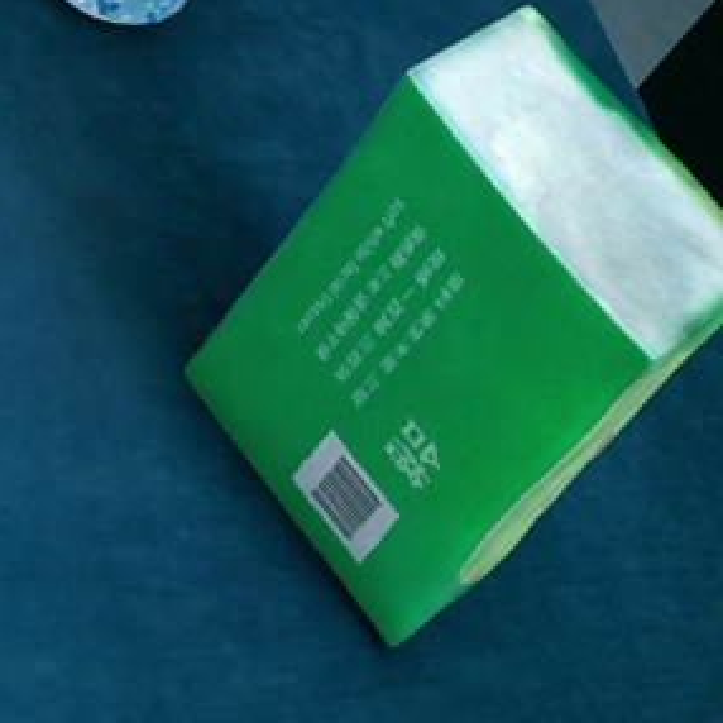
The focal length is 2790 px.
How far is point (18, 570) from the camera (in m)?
0.713
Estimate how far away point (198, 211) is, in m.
0.821
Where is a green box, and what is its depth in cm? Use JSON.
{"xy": [552, 307], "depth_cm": 67.5}
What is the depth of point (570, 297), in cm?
67.0
